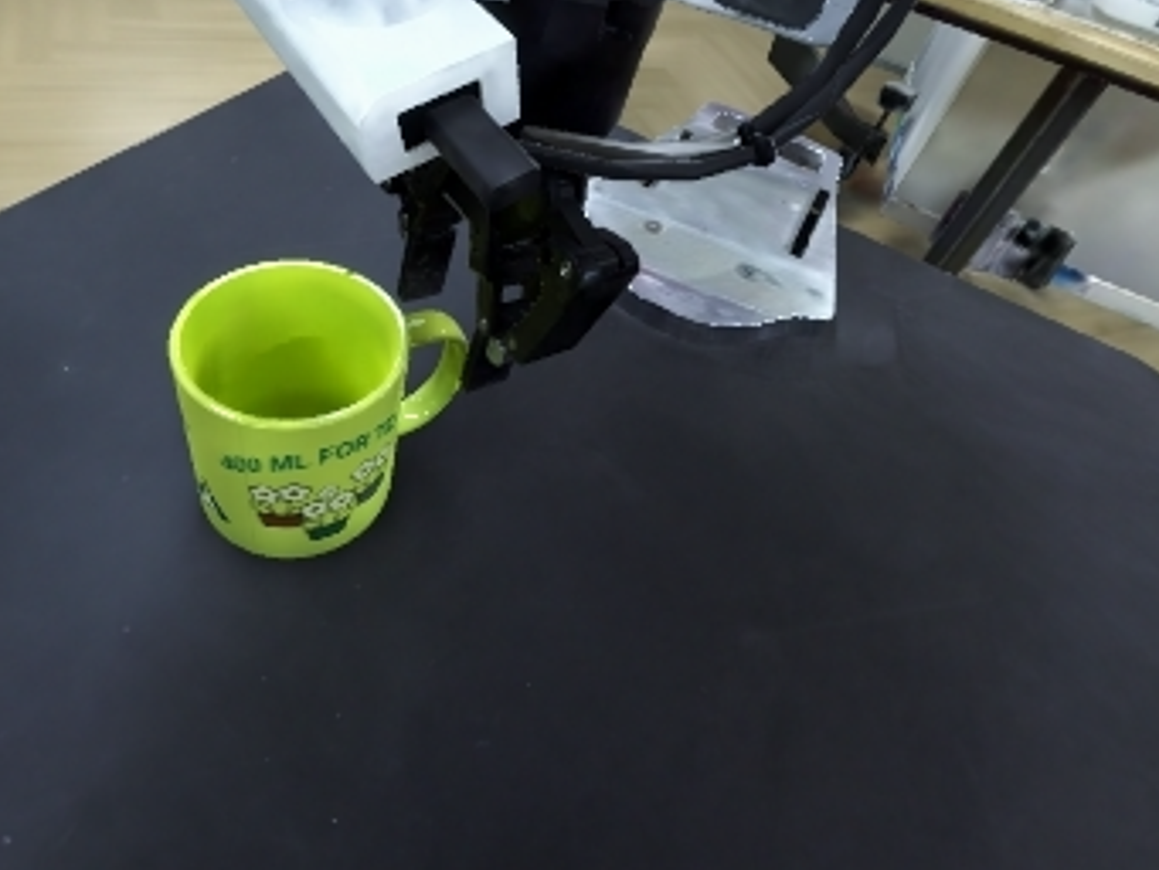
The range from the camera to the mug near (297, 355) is 351 millimetres.
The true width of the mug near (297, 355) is 98 millimetres.
